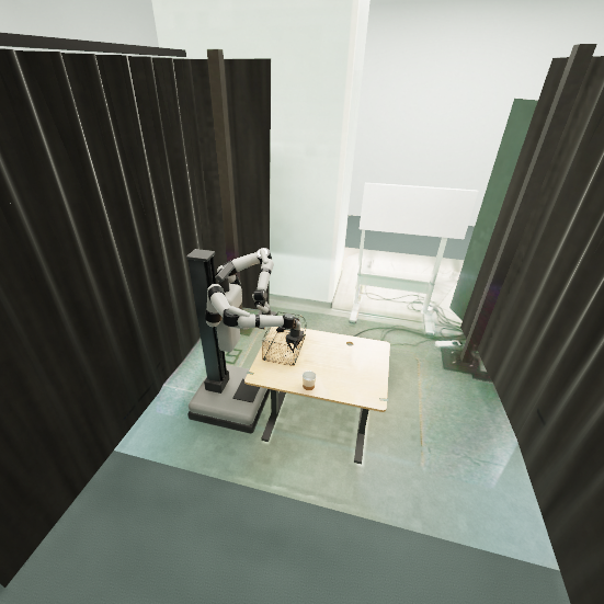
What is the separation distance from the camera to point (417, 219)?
307.3 centimetres

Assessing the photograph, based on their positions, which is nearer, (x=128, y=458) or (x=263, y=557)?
(x=263, y=557)

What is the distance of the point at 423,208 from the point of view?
301.7cm

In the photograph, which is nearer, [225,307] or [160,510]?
[225,307]

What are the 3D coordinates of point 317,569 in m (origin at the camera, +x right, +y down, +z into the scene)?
(0.073, 1.346, 1.764)

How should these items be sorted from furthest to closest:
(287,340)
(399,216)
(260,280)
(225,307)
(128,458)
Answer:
1. (399,216)
2. (128,458)
3. (260,280)
4. (287,340)
5. (225,307)

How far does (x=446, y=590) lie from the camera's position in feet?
5.653

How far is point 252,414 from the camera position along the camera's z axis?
235.7 cm

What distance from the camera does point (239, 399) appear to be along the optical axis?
96.06 inches

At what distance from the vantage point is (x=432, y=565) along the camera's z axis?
1812 mm

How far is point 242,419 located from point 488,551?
5.012 ft

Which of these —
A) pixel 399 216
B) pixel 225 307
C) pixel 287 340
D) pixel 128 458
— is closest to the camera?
pixel 225 307

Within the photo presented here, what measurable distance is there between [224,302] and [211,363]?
28.91 inches

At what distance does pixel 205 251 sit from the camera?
2.037 m

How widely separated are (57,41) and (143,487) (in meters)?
2.292

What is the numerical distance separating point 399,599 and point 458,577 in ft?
1.080

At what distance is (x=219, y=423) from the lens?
239.5cm

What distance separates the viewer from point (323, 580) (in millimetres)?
1726

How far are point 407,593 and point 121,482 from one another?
167.5 centimetres

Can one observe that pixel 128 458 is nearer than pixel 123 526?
No

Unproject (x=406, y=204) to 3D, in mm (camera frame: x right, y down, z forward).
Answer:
(844, -794, 3029)

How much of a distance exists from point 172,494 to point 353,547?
3.480 feet

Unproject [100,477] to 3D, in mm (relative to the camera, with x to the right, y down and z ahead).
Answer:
(-1244, 1081, 2112)
